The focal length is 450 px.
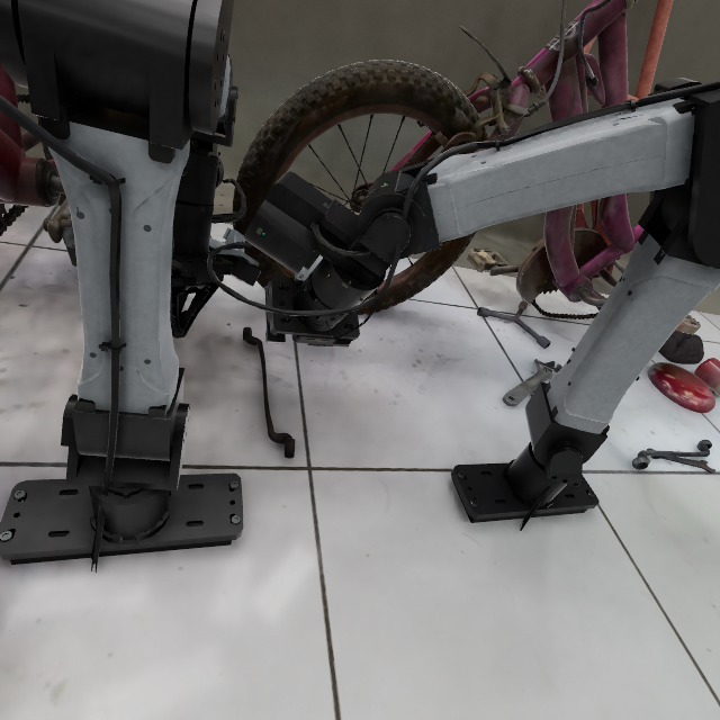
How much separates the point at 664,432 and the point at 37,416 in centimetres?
94.9

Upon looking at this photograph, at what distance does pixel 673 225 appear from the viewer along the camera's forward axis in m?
0.36

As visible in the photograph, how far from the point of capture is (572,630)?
48.3cm

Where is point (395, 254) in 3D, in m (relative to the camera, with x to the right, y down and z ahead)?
(0.029, -0.085, 0.368)

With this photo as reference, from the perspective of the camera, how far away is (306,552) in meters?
0.47

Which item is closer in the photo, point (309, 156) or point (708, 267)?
point (708, 267)

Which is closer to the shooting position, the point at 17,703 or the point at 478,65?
the point at 17,703

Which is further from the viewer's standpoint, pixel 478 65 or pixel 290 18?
pixel 478 65

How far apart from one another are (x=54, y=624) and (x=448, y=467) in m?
0.44

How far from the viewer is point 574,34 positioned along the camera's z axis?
1.878ft

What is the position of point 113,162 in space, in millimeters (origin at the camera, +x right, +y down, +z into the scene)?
(-126, -101, 232)

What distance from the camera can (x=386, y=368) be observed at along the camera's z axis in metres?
0.72

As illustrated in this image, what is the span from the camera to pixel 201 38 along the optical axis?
0.20 metres

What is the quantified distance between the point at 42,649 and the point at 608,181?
0.56m

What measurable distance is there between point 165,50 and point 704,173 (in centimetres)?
33.5

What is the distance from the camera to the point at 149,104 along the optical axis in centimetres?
22.0

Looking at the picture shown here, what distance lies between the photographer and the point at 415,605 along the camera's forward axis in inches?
17.96
